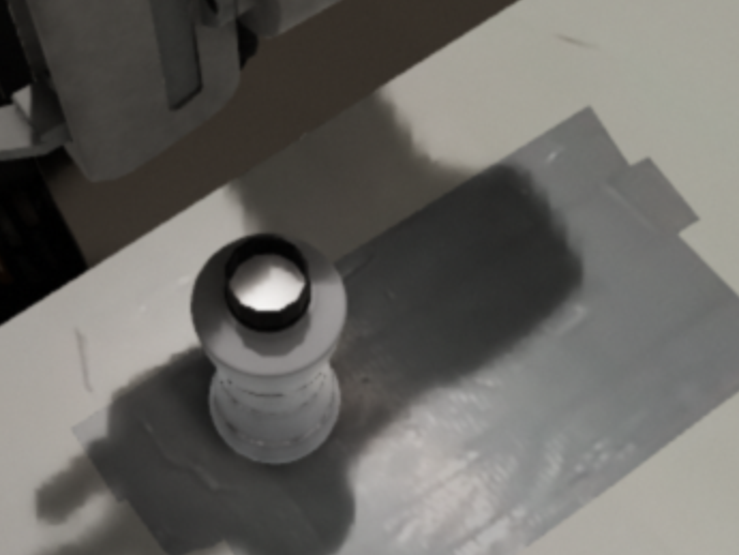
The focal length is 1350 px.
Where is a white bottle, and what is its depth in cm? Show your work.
Location: (266, 350)
Edges: (204, 348), (336, 348)
Span in the image = 336 − 204 = 132 px
Actual span ≈ 5.5 cm
Depth = focal length × actual span ÷ span in the image = 1350 × 5.5 ÷ 132 = 56.2 cm
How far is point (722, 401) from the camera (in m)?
0.734
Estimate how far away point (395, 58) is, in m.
1.665
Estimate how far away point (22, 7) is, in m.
0.473
